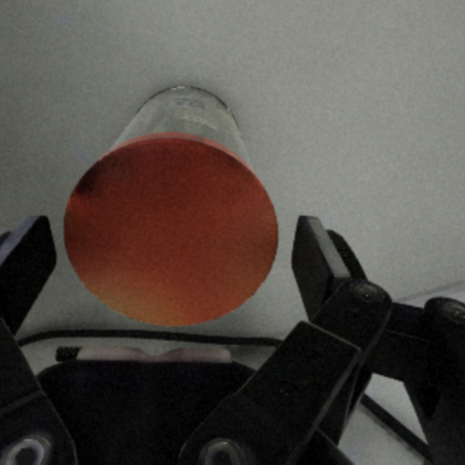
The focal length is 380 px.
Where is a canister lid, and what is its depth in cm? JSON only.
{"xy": [136, 234], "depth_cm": 13.5}
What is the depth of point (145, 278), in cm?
14.2
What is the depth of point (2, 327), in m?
0.075
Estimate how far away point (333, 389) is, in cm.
6.4
